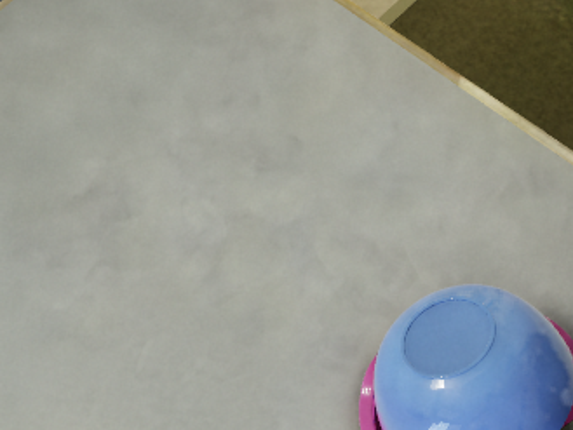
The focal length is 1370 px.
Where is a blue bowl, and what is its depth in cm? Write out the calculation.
Pixel: (469, 380)
Endpoints: (381, 427), (560, 337)
Span in the image = sqrt((560 - 381)^2 + (427 - 337)^2) = 200 px
Actual span ≈ 14.2 cm
Distance = focal length * actual span / span in the image = 1370 * 14.2 / 200 = 97.3 cm
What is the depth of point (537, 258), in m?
1.090
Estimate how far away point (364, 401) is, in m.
1.018
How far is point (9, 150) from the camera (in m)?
1.142
